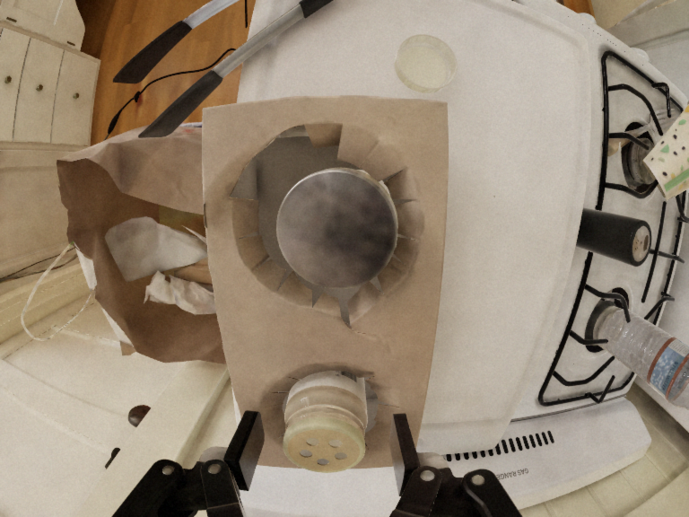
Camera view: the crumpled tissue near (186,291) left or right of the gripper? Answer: left
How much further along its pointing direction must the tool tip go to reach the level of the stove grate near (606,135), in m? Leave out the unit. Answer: 0.114
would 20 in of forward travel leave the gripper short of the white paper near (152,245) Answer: no
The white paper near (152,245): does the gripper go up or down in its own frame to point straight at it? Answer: up
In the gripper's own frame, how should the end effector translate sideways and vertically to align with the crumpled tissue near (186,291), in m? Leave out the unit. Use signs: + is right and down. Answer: -0.244, 0.023
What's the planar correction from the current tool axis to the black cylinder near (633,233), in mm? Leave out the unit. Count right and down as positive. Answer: 229, -97
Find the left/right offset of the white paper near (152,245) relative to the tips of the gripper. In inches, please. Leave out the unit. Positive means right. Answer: -10.8
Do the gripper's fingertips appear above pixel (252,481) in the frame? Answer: yes
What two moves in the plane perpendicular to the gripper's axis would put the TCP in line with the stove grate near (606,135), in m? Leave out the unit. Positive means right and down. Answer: 0.292, -0.197
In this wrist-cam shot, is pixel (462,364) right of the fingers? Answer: yes
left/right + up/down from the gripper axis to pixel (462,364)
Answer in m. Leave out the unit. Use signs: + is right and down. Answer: 0.111, 0.026
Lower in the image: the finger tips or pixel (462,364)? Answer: the finger tips
